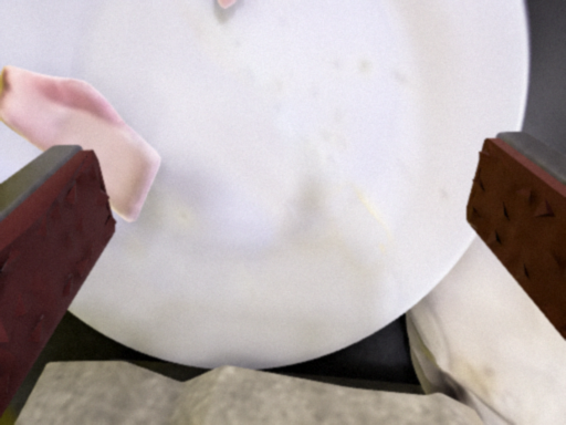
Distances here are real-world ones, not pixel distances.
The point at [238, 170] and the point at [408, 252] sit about 0.09 meters from each other.
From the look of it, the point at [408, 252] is 0.18 meters from the camera.
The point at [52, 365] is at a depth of 0.20 meters.
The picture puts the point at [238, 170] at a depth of 0.20 meters.
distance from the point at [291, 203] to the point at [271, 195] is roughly 0.01 meters
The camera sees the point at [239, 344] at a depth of 0.19 meters.
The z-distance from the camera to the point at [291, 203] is 0.20 meters.
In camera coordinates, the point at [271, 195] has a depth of 0.20 meters.
